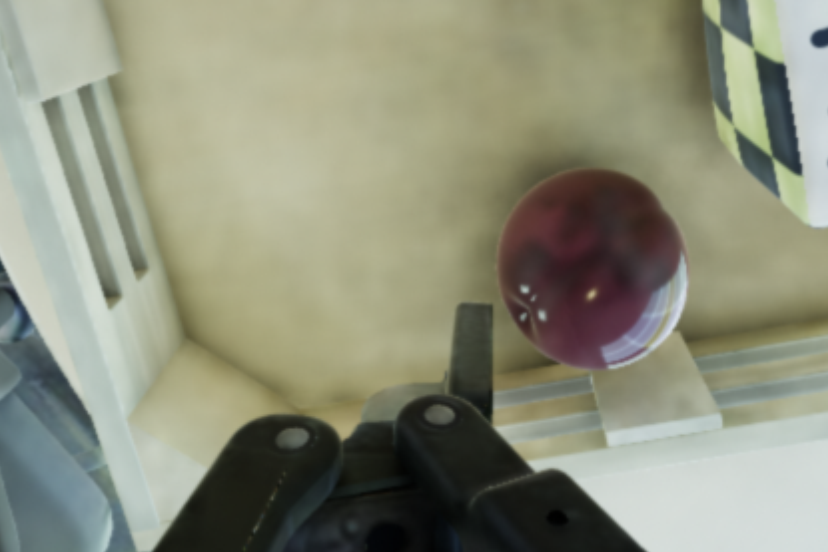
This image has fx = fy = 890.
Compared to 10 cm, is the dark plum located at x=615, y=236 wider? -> Nope.
